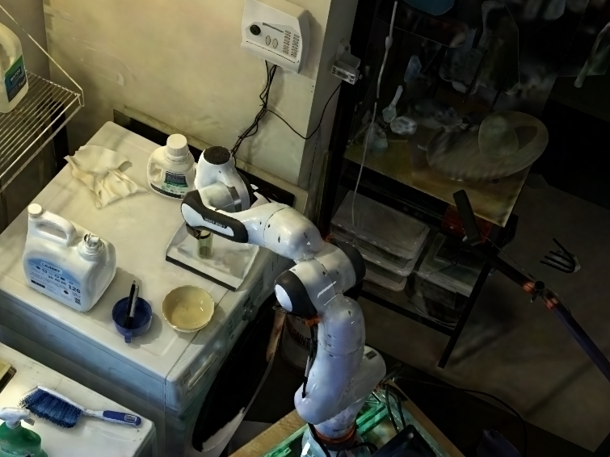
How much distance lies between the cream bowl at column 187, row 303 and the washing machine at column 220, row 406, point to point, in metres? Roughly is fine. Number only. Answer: 0.4
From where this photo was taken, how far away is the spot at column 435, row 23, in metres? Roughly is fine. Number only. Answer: 2.8
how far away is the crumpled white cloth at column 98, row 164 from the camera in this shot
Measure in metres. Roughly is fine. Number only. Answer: 3.0
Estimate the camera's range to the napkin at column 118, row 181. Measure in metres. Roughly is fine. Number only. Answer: 3.0
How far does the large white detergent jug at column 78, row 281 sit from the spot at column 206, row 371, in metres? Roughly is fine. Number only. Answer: 0.4
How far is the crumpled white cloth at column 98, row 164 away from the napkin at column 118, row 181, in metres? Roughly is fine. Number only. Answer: 0.1
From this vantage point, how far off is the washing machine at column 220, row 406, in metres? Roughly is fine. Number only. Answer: 3.0
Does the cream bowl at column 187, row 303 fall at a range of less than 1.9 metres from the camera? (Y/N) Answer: N.
